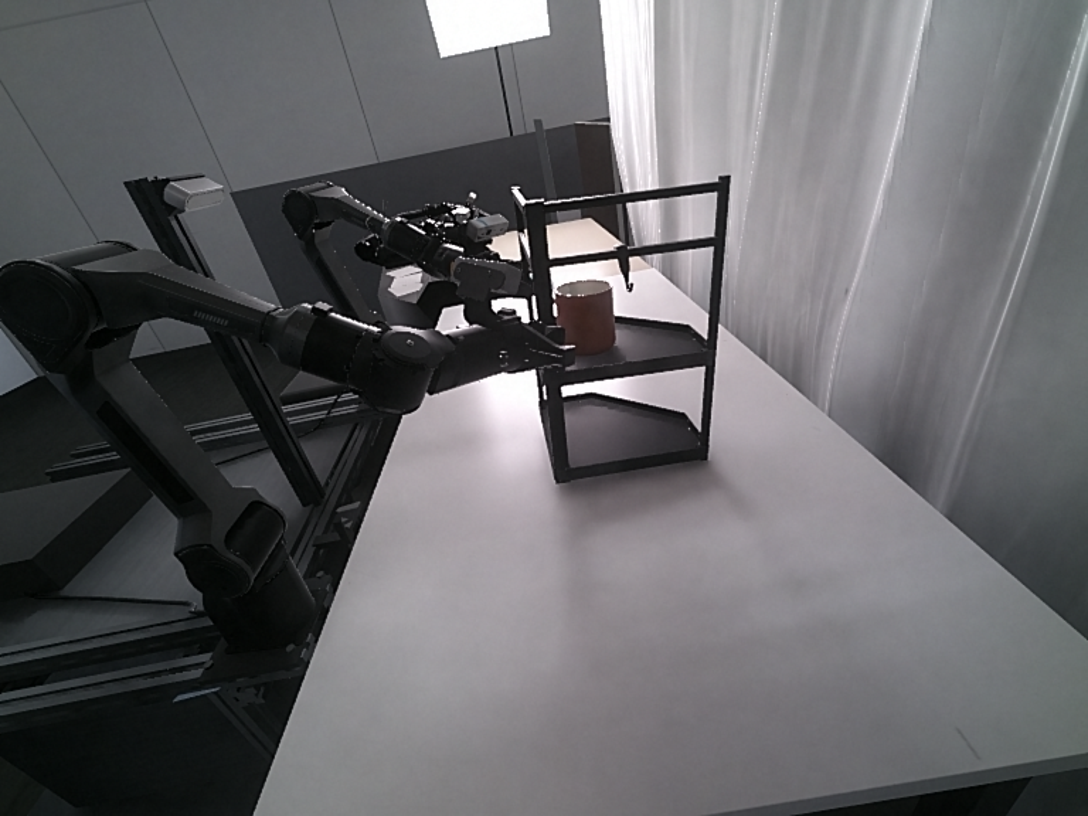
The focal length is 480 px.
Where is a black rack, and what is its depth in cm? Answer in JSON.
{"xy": [594, 448], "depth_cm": 75.3}
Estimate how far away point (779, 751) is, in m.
0.39
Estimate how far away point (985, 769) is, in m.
0.36
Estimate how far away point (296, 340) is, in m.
0.39
